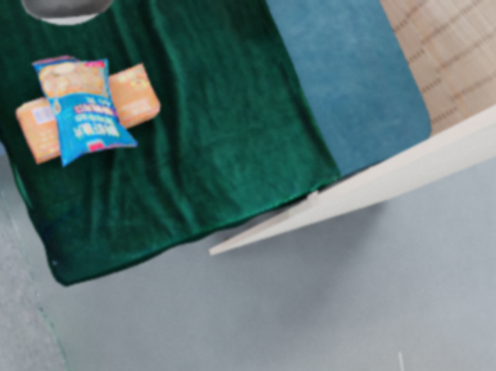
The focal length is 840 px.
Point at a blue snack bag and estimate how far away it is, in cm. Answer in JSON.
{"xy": [89, 96], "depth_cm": 134.4}
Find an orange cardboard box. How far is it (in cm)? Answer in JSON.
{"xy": [132, 81], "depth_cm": 139.8}
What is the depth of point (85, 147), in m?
1.352
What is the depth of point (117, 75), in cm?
139.5
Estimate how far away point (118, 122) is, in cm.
136.9
